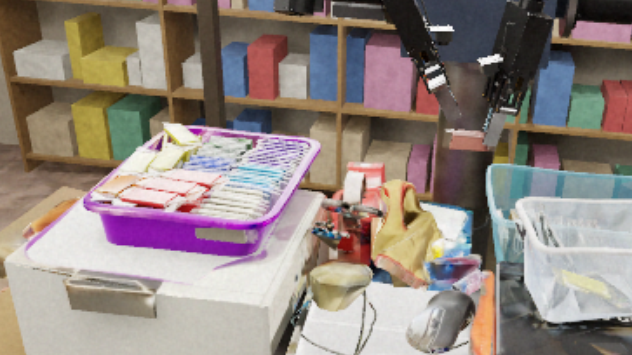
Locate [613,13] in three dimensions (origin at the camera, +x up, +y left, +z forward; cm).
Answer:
(33.1, -59.7, 127.7)

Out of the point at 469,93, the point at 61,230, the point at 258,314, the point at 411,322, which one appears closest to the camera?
the point at 258,314

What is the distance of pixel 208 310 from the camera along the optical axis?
2.756 feet

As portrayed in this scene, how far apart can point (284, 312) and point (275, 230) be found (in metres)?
0.13

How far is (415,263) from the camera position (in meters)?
0.97

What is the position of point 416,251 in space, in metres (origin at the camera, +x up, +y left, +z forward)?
(-0.110, -0.151, 0.990)

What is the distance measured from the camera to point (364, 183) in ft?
3.58

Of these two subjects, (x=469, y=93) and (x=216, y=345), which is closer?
(x=216, y=345)

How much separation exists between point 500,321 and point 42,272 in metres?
0.58

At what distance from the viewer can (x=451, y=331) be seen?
87.3 centimetres

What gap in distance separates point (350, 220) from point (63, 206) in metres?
0.44

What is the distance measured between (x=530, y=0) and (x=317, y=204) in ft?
1.44

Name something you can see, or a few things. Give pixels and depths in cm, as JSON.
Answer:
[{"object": "computer mouse", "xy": [446, 326], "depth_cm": 87.8}, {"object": "purple tray", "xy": [166, 235], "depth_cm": 91.0}, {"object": "translucent plastic box", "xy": [564, 282], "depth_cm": 80.5}]

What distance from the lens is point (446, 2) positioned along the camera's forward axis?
1311 millimetres

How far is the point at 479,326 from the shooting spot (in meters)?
0.86

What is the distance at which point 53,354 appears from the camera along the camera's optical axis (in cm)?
96.4

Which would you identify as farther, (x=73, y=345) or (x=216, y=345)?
(x=73, y=345)

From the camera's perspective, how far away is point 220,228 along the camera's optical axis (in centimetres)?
87.8
